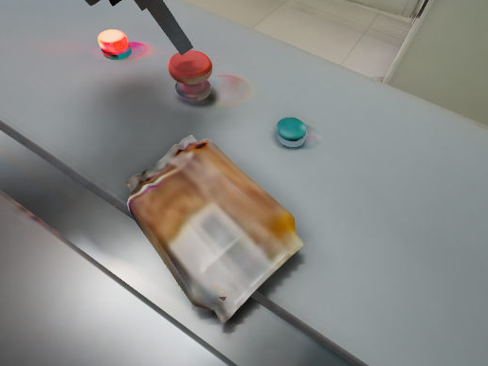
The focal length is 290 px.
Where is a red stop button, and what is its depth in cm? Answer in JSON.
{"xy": [178, 67], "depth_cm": 24.3}
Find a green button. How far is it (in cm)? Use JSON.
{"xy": [291, 132], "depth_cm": 23.9}
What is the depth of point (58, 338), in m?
0.121
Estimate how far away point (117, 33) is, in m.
0.290
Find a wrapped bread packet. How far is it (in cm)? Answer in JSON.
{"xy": [205, 228], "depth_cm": 16.7}
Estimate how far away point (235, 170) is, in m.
0.195
